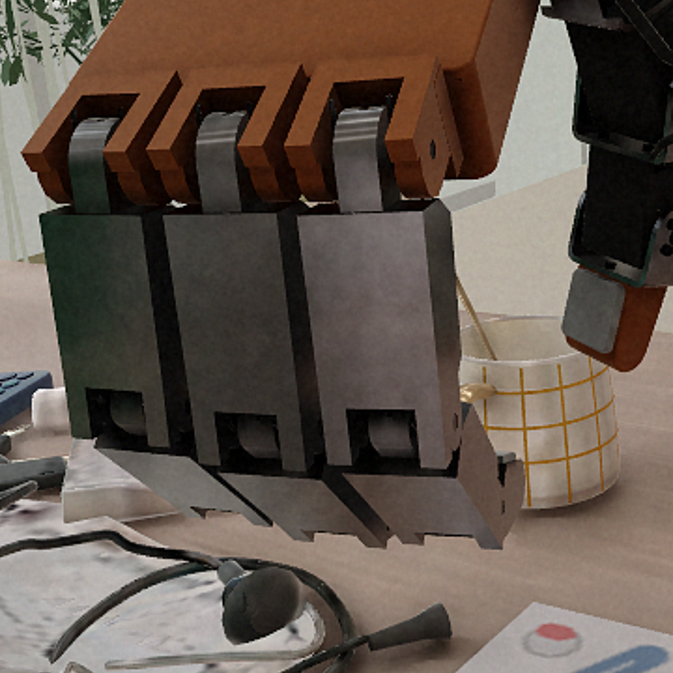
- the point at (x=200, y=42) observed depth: 31.8 cm
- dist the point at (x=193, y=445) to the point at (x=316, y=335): 6.0 cm
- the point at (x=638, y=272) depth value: 38.2 cm
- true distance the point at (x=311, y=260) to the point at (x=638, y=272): 15.0 cm
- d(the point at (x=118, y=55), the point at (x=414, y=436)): 13.6 cm
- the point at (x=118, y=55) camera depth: 32.5 cm
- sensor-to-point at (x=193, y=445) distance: 32.1 cm
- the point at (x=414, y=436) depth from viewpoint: 29.3 cm
